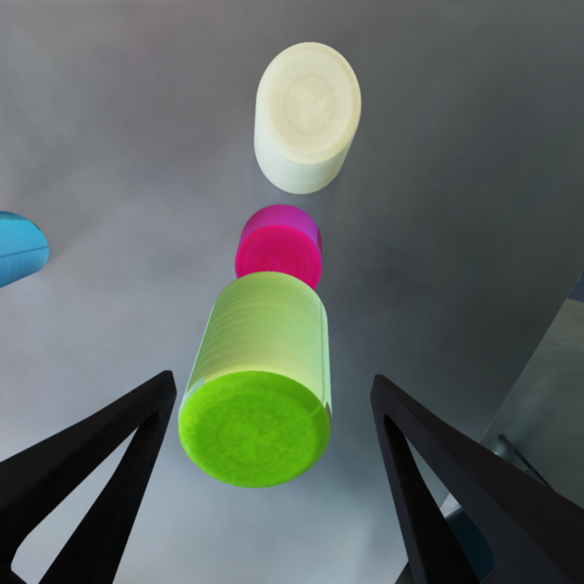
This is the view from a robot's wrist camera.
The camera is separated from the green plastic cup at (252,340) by 9 cm.
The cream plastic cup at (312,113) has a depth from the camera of 13 cm.
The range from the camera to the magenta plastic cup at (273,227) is 14 cm.
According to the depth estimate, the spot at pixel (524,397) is 122 cm from the camera.
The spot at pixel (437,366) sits 28 cm from the camera.
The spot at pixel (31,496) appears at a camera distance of 5 cm.
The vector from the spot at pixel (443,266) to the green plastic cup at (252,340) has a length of 22 cm.
